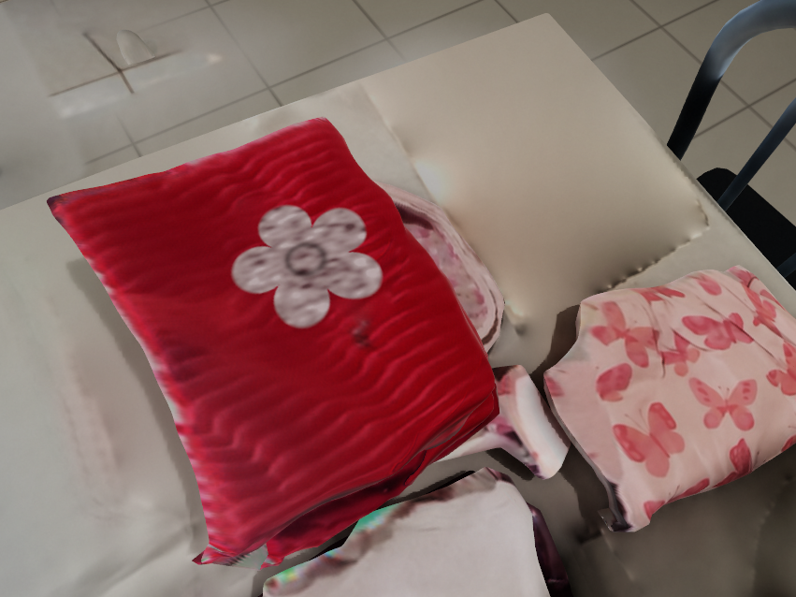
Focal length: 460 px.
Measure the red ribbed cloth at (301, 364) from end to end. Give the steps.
Physical size: about 27.7 cm
Edges: (216, 153), (363, 517)
Size in the image = sqrt((363 - 216)^2 + (517 - 153)^2) = 393 px
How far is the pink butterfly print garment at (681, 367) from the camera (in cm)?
37.6
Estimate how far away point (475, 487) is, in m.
0.341
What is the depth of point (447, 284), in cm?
32.3
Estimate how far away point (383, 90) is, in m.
0.534
